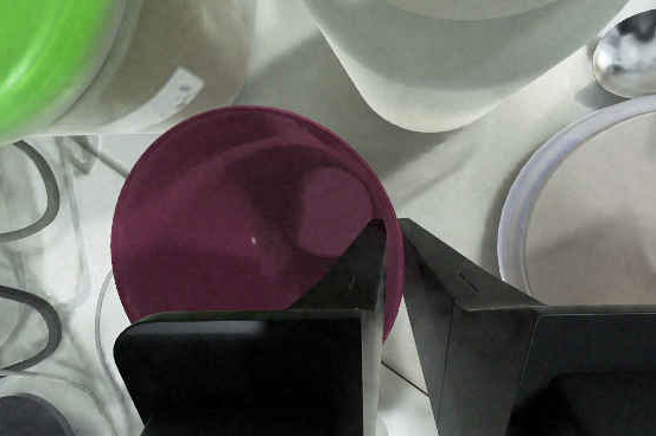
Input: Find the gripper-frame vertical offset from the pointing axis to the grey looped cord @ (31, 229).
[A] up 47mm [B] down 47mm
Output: B
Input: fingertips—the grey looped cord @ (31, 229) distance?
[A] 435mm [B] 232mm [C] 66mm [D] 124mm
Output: B
